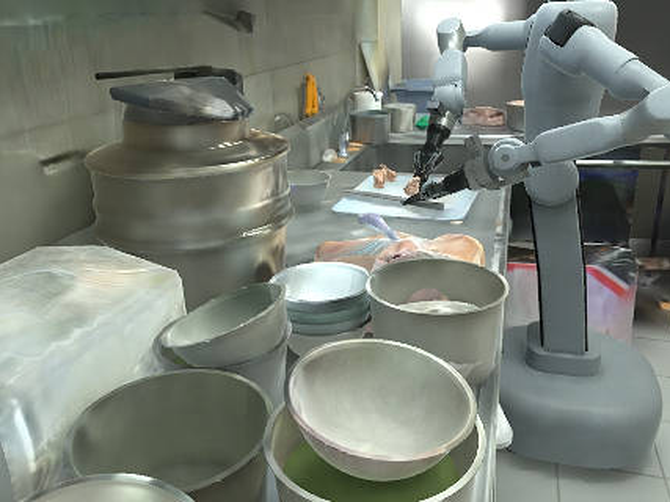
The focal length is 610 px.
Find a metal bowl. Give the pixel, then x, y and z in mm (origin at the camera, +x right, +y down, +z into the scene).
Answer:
(355,396), at (21, 152, 632)

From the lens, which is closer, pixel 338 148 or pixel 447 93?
pixel 447 93

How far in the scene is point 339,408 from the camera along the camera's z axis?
2.030ft

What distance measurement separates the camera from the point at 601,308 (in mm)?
2466

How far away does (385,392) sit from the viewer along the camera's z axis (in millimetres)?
635

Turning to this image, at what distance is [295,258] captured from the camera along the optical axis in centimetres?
132.0

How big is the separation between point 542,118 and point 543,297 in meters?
0.534

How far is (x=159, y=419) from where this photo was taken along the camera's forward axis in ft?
2.255

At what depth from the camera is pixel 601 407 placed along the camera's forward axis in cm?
175.2

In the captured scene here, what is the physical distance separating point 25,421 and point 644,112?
1.218 meters

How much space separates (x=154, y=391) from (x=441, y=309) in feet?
1.397

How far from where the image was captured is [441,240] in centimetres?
104.2

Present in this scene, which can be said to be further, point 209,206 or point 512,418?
point 512,418

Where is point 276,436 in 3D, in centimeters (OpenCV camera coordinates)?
(-5.6, 17.9, 58.3)

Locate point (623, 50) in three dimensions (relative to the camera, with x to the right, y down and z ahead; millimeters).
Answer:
(635, -440, 1329)

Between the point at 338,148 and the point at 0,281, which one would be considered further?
the point at 338,148

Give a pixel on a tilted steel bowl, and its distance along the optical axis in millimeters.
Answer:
(204,328), 827 millimeters

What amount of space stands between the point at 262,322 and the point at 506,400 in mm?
1332

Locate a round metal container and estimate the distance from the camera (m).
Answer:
[393, 278], 0.936 m

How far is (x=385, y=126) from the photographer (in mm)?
2457
